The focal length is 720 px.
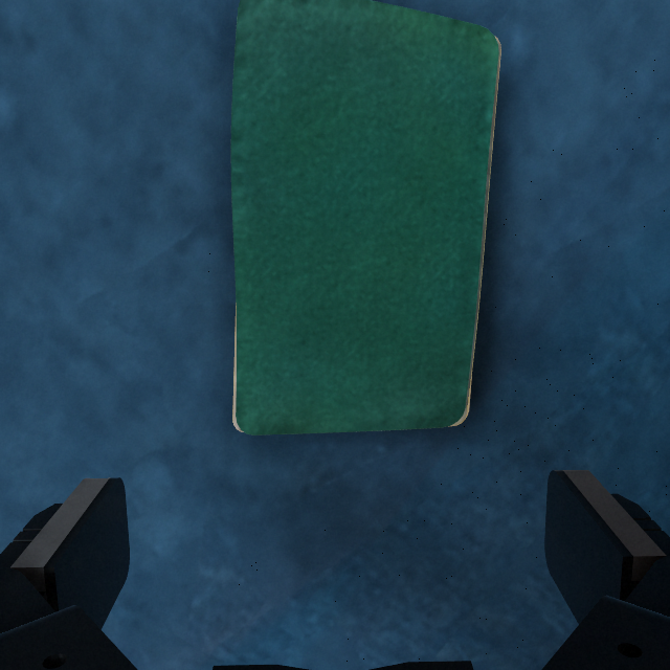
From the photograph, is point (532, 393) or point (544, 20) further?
point (532, 393)

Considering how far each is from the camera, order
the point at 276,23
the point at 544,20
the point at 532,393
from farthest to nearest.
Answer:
the point at 532,393 → the point at 544,20 → the point at 276,23

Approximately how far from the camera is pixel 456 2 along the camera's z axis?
0.689ft

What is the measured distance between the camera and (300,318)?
19.9 centimetres

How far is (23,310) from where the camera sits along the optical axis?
229 mm

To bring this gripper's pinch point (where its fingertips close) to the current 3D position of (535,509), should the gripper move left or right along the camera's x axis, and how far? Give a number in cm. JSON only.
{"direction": "right", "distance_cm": 6.7}

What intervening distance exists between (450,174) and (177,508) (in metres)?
0.140

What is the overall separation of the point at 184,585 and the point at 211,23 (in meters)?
0.181

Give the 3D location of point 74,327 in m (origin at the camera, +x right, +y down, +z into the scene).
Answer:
(-0.082, -0.002, 0.230)

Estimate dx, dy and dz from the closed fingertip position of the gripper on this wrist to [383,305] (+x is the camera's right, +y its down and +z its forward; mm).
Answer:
(13, -44, 45)

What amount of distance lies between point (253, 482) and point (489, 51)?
0.149 m

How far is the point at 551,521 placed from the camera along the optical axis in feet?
0.474

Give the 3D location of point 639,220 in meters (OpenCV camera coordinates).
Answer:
(0.094, -0.035, 0.223)

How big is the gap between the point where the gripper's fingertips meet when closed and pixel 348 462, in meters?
0.087

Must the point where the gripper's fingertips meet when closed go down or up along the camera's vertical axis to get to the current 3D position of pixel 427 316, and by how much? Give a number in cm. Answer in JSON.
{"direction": "up", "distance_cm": 4.1}

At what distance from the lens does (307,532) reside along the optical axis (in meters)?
0.244

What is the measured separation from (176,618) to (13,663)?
18.6 centimetres

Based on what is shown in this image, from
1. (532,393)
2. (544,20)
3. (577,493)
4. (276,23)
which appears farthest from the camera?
(532,393)

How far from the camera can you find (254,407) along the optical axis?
0.204 m

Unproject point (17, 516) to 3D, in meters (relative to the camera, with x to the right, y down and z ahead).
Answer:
(-0.107, 0.061, 0.243)

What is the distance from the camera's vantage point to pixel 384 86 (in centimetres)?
18.6

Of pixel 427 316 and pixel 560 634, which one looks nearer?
pixel 427 316

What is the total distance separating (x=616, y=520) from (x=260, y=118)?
128 mm

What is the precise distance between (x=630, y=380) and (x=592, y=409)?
0.015m

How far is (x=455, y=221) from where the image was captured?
194 millimetres

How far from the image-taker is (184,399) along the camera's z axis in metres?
0.235

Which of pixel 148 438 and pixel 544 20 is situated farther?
pixel 148 438
